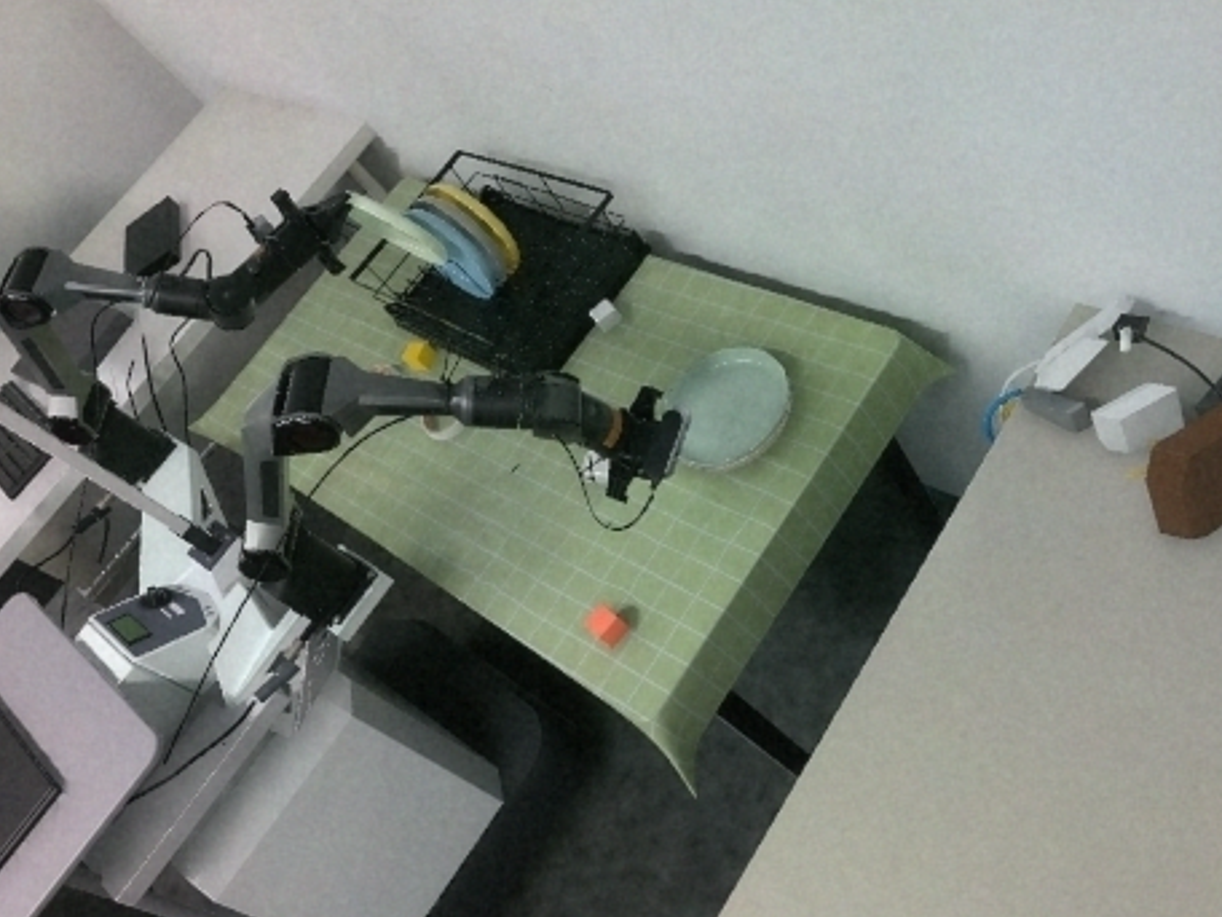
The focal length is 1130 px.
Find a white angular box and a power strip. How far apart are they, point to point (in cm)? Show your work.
White angular box: pixel (1121, 419), depth ≈ 111.2 cm
Power strip: pixel (1065, 360), depth ≈ 116.5 cm
Gap in the image plane ≈ 7.6 cm
Depth gap = 116.5 - 111.2 = 5.3 cm
Distance = sqrt(gap in the image plane^2 + depth gap^2) = sqrt(7.6^2 + 5.3^2) = 9.3 cm
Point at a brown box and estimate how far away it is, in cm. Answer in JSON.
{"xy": [1183, 492], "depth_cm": 101.3}
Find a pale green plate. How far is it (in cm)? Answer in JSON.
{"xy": [730, 398], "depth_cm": 152.1}
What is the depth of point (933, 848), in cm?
104.4
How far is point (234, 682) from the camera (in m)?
1.610
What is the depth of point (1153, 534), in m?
1.106
